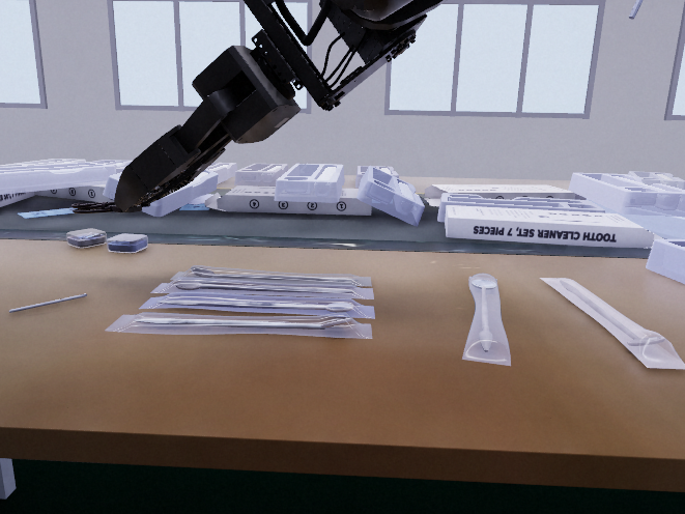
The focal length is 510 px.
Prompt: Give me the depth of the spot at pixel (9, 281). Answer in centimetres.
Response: Around 45.5 cm.

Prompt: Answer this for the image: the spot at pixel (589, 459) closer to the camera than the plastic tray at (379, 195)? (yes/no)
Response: Yes.

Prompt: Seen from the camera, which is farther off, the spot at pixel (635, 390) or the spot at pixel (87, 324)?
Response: The spot at pixel (87, 324).

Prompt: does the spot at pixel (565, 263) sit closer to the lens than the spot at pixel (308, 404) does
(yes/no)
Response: No.

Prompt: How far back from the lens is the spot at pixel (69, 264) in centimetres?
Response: Around 51.1 cm.

